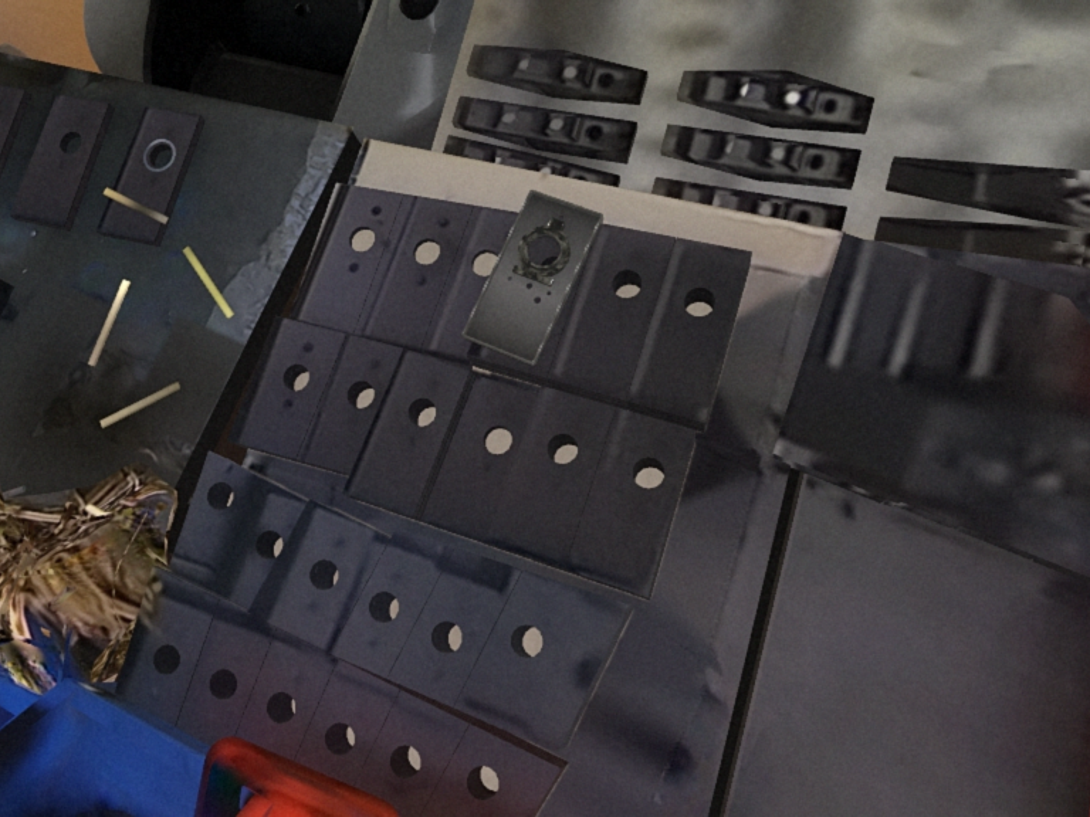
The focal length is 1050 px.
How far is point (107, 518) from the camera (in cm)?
70.0
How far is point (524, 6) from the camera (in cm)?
89.3
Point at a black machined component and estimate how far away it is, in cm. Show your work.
Position in the image: (700, 148)
Edge pixels: (661, 145), (857, 171)
Size in pixels = √((857 − 661)² + (171 − 145)²) = 198 px
True size ≈ 14.4 cm
Distance from the camera = focal length × true size ÷ size in pixels = 1050 × 14.4 ÷ 198 = 76.4 cm
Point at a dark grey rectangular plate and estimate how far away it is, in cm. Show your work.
Position in the image: (547, 502)
Edge pixels: (524, 555), (578, 395)
Size in pixels = √((578 − 524)² + (555 − 395)²) = 169 px
True size ≈ 10.4 cm
Distance from the camera = focal length × true size ÷ size in pixels = 1050 × 10.4 ÷ 169 = 64.6 cm
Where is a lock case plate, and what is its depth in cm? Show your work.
Position in the image: (517, 322)
Edge pixels: (498, 351), (567, 201)
Size in pixels = √((567 − 498)² + (351 − 201)²) = 165 px
True size ≈ 10.9 cm
Distance from the camera = focal length × true size ÷ size in pixels = 1050 × 10.9 ÷ 165 = 69.4 cm
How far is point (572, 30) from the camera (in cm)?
87.7
